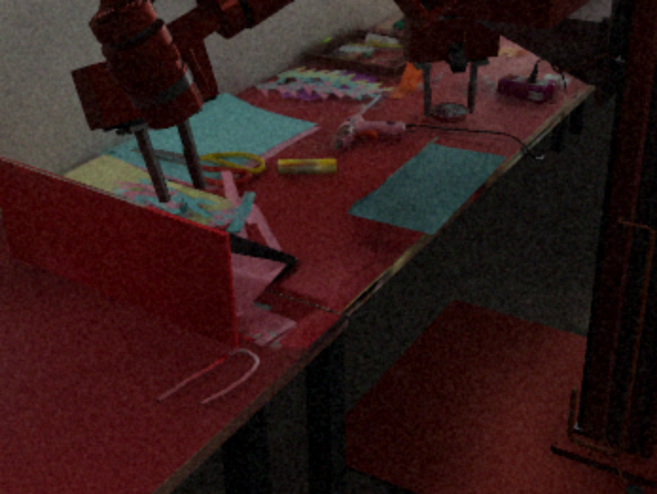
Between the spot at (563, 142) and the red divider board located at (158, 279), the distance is 258.3 cm.
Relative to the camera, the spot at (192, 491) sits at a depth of 196.9 cm.
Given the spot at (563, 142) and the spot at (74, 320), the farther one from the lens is the spot at (563, 142).
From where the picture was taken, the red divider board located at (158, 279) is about 112.5 cm away.
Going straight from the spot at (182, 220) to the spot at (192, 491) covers 105.8 cm.
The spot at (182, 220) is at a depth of 105.6 cm.
